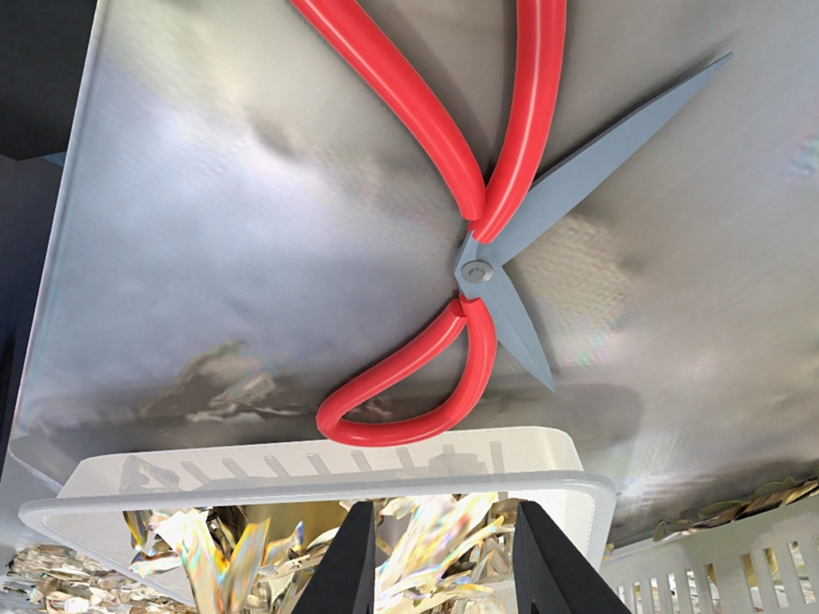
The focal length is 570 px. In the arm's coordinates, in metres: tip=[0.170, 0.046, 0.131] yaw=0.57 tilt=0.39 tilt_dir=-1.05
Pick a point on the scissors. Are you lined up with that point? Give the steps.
Scissors: at (353, 35)
Going straight down, the gripper lands at: (438, 212)
Offset right in the image ≈ -0.018 m
Offset up in the image ≈ 0.050 m
Image right, in the arm's axes = (cos(yaw), sin(yaw)) = (cos(0.57), sin(0.57)) = (0.842, 0.540)
Image up, in the arm's axes = (-sin(yaw), cos(yaw)) = (-0.540, 0.842)
Move = offset right × image right + offset up × image up = -0.018 × (0.842, 0.540) + 0.050 × (-0.540, 0.842) = (-0.042, 0.032) m
Goal = tip + move = (0.170, 0.046) + (-0.042, 0.032) = (0.128, 0.078) m
Length of the move = √((-0.042)² + 0.032²) = 0.053 m
Lined up (within 0.02 m)? 0.053 ≥ 0.02, so no
